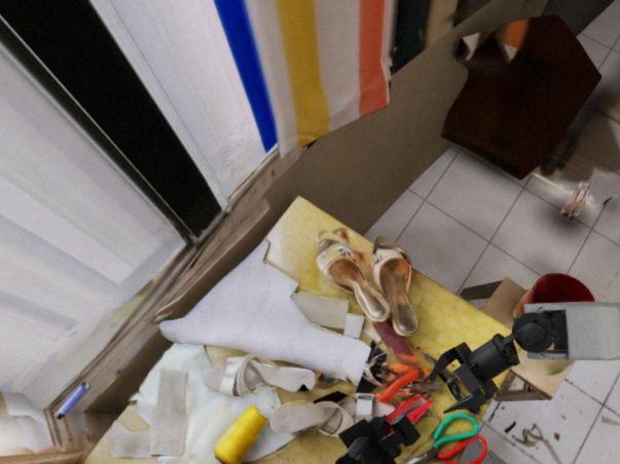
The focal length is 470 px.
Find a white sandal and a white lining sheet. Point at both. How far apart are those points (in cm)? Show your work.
White sandal: at (239, 382), depth ~ 103.8 cm
White lining sheet: at (232, 309), depth ~ 115.2 cm
Gap in the image plane ~ 15.1 cm
Depth gap = 115.2 - 103.8 = 11.4 cm
Straight-line distance = sqrt(gap in the image plane**2 + depth gap**2) = sqrt(15.1**2 + 11.4**2) = 18.9 cm
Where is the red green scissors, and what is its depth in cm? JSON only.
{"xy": [413, 462], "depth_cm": 103.3}
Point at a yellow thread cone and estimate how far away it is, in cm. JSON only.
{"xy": [246, 429], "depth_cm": 101.8}
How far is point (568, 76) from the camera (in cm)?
150.6
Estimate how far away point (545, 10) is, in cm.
180.5
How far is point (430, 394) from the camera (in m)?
1.06
